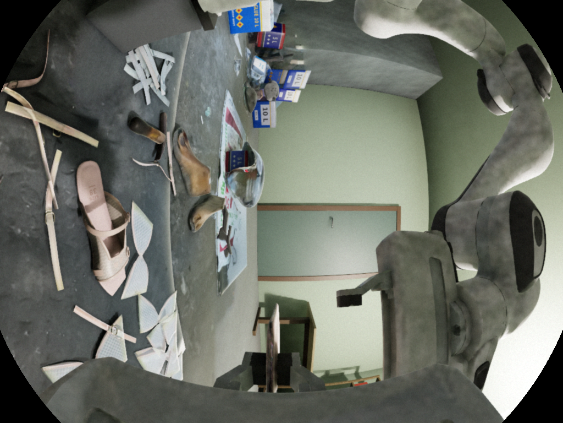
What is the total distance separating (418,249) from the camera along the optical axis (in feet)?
0.521

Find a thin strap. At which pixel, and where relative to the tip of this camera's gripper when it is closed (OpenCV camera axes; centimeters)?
[48, 174], offset (-31.9, -15.3, 3.8)

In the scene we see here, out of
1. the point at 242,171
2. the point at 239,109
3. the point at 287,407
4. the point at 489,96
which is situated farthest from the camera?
the point at 239,109

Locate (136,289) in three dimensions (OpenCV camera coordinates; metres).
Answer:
(-0.333, 0.180, 0.380)

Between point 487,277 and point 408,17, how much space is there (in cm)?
42.6

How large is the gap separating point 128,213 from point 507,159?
670 millimetres

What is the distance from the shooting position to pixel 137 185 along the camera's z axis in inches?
16.07

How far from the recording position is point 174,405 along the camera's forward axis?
5.2 cm

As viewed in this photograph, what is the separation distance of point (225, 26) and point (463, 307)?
4.894 ft

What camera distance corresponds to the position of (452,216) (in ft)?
0.703

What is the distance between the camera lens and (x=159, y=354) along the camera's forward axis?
1.342ft

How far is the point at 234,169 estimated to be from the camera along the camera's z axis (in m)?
1.097

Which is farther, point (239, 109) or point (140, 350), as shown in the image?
point (239, 109)

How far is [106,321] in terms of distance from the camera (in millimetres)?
265

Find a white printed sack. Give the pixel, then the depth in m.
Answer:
(231, 267), 1.284 m

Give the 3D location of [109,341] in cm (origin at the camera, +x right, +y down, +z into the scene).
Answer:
(-32.7, 24.7, 24.8)

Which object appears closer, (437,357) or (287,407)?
(287,407)

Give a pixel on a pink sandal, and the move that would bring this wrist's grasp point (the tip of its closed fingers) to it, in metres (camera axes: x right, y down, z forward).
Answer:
[109, 267], offset (-0.294, -0.004, 0.151)

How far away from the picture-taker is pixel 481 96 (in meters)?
0.273

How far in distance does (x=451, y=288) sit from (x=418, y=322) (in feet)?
0.163
